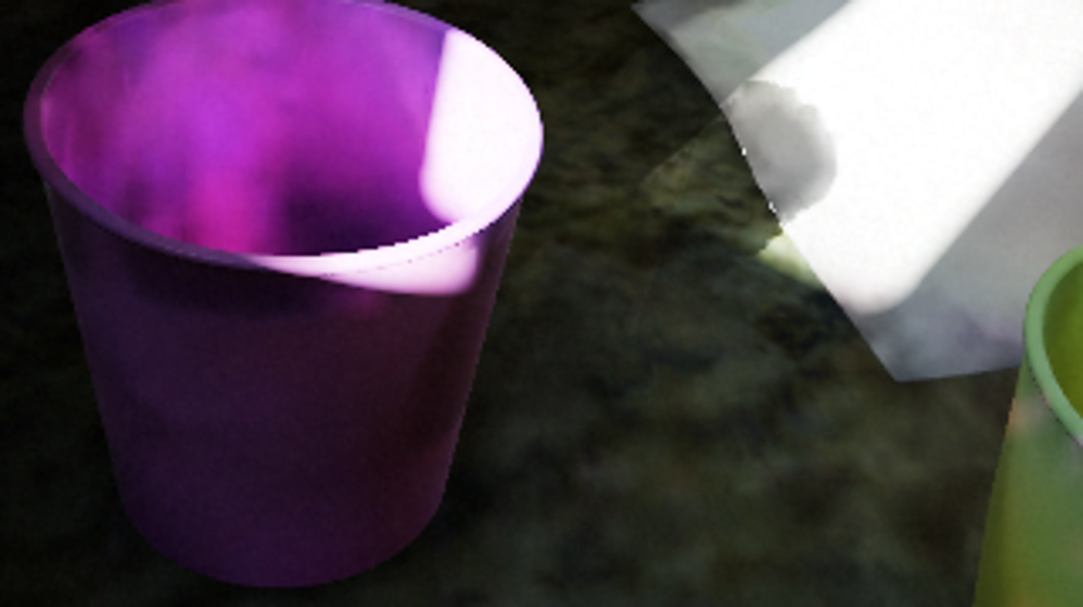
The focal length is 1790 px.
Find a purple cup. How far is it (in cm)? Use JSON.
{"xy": [288, 389], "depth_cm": 28.9}
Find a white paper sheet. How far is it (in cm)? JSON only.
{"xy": [889, 59], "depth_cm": 52.1}
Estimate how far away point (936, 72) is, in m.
0.520
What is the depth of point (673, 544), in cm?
35.0
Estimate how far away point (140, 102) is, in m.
0.325
